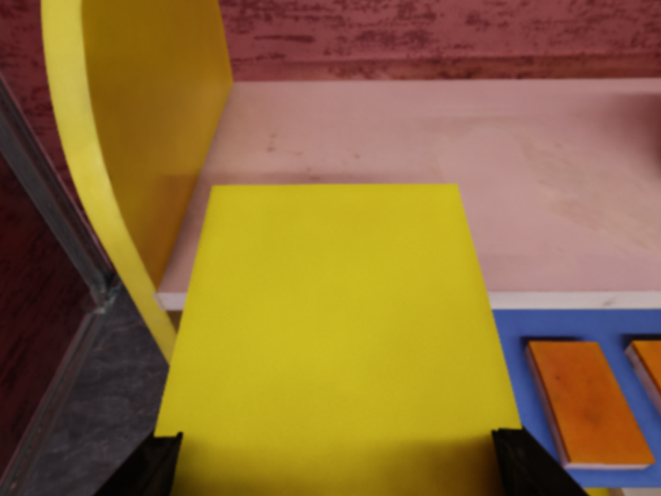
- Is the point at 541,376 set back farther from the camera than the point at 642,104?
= yes
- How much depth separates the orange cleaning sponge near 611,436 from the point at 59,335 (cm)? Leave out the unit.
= 29.5
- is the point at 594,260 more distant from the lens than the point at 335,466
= yes
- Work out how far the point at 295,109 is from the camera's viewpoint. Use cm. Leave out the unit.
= 28.5
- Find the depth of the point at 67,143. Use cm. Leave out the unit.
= 13.4
